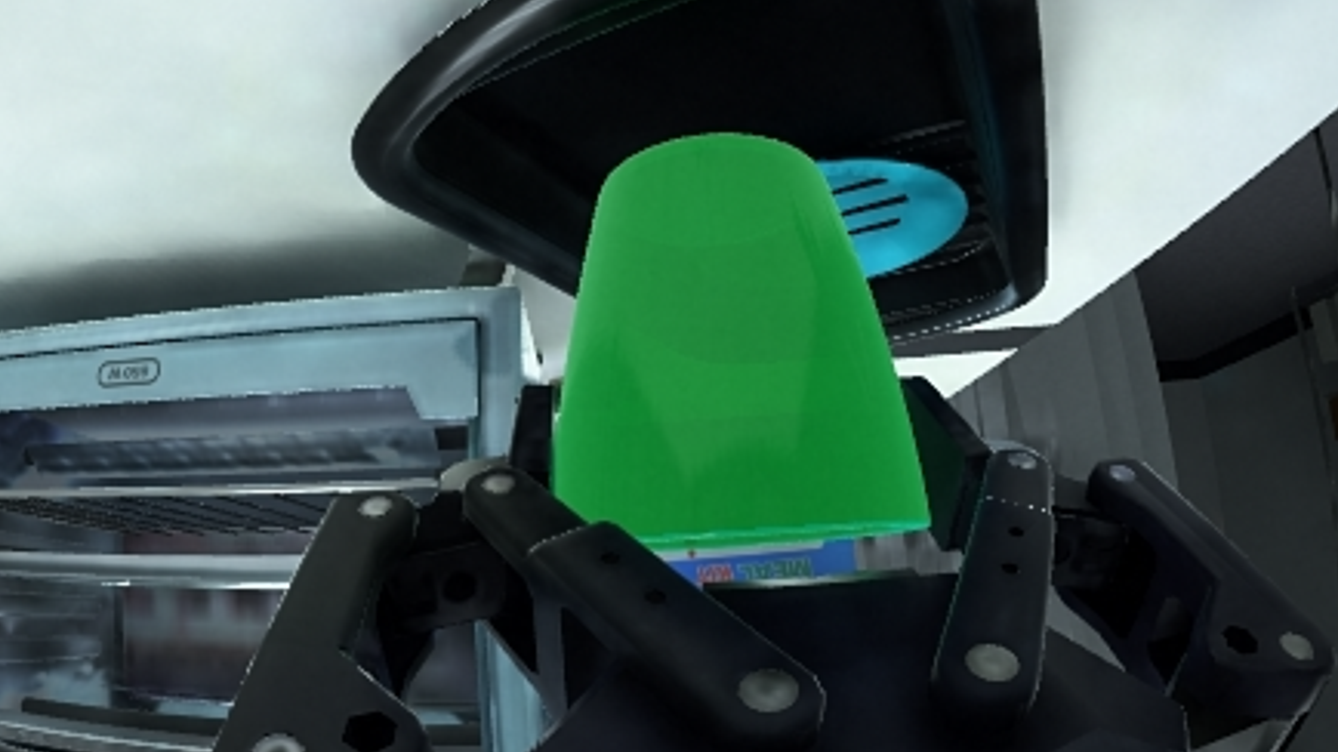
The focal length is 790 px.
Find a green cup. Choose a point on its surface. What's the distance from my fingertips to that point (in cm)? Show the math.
Where the fingertips would meet: at (720, 403), depth ≈ 17.3 cm
Green cup: at (747, 251), depth ≈ 13.6 cm
Forward = object depth − fingertip depth = 13.6 − 17.3 = -3.7 cm
Right of the fingertips ≈ 0.0 cm
Down from the fingertips ≈ -2.7 cm
Straight-line distance = √(forward² + right² + down²) = √((-3.7)² + 0.0² + (-2.7)²) = 4.6 cm
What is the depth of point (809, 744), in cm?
7.2
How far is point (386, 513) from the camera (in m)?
0.110
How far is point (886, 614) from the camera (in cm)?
9.3
